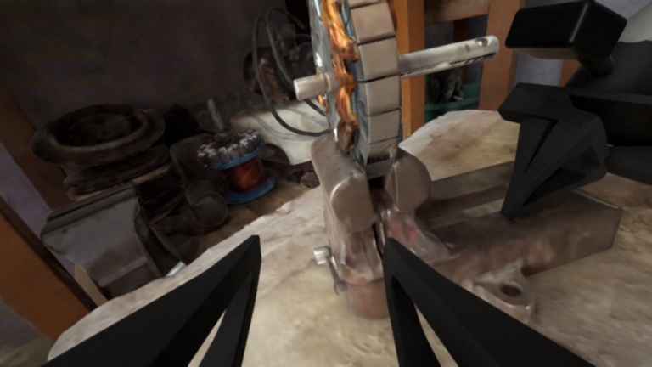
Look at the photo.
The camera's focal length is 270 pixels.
Laterally, the stator core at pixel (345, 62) lies away from the gripper tips by 1.3 centimetres to the right.
Measured from the fingertips in the gripper frame, pixel (364, 23) lies 2.0 centimetres to the right, 8.2 centimetres up and 6.0 centimetres forward.
In the wrist view, the vertical jog that puts the tool tip in line with the stator core is 6.4 centimetres up.
The estimated depth of the stator core from the camera is 14.8 centimetres.
Compared with the jaws, pixel (451, 221) is off to the right.
For the fingertips to be even with pixel (332, 186), the arm must advance 6.5 centimetres.
